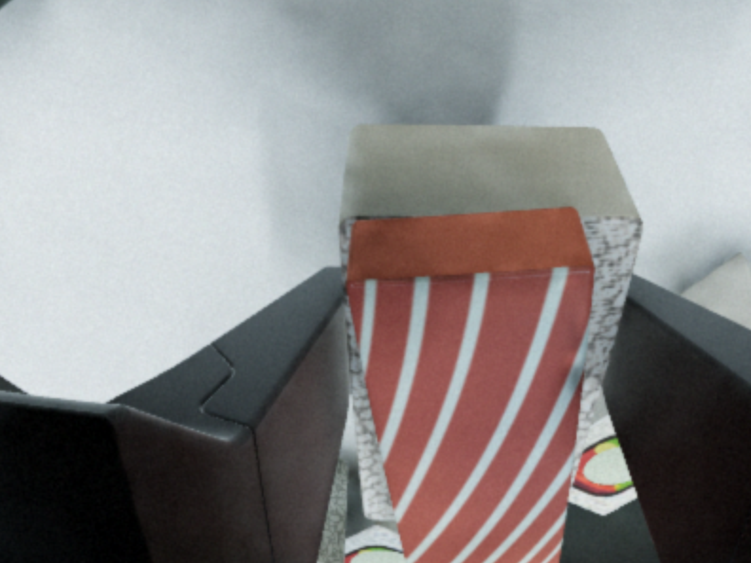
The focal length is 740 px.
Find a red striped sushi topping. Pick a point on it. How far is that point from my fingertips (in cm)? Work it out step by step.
Where the fingertips would meet: at (462, 302), depth ≈ 11.0 cm
Red striped sushi topping: at (471, 319), depth ≈ 7.7 cm
Ahead = object depth - fingertip depth = 7.7 - 11.0 = -3.3 cm
Right of the fingertips ≈ 0.0 cm
Down from the fingertips ≈ -0.4 cm
Total distance = √(ahead² + right² + down²) = √((-3.3)² + 0.0² + (-0.4)²) = 3.3 cm
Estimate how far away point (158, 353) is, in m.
0.17
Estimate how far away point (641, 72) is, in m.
0.13
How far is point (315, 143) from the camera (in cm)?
14.0
